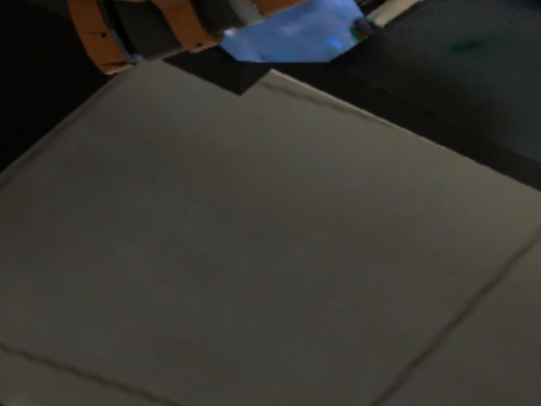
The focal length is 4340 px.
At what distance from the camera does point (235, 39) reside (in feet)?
9.89

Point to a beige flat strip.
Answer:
(388, 10)

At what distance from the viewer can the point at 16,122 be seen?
4.09 metres

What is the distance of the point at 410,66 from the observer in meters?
3.04

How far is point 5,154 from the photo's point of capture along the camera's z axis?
4100mm

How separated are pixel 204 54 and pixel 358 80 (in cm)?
11.1

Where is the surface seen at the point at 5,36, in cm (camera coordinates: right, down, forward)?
(-24.5, -15.4, 401.4)

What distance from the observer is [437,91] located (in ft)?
9.92

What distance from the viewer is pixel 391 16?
3084 mm

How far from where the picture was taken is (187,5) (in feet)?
9.02

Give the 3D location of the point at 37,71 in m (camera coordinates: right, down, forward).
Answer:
(-0.219, -0.124, 4.091)

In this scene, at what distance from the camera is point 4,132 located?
160.68 inches
